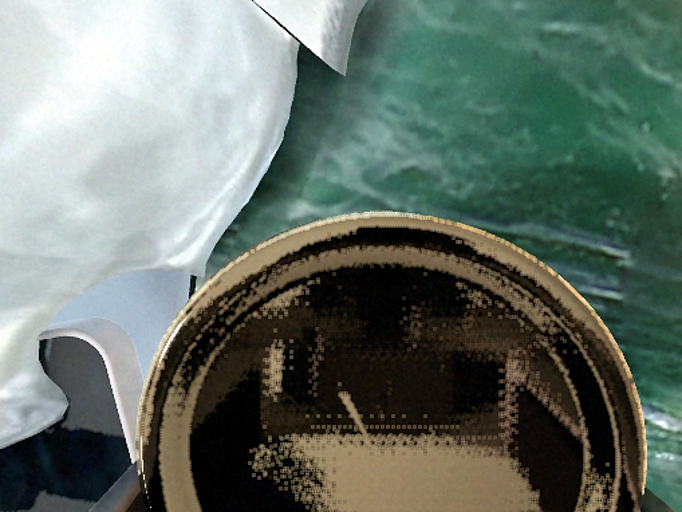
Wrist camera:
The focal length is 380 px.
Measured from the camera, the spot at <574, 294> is 50 mm away.
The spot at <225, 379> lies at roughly 56 mm from the camera.
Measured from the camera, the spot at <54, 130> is 60 mm away.
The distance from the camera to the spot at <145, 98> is 64 mm.
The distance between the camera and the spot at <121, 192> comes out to 74 mm.
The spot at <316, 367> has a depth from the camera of 55 mm.
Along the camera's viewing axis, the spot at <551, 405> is 54 mm out.
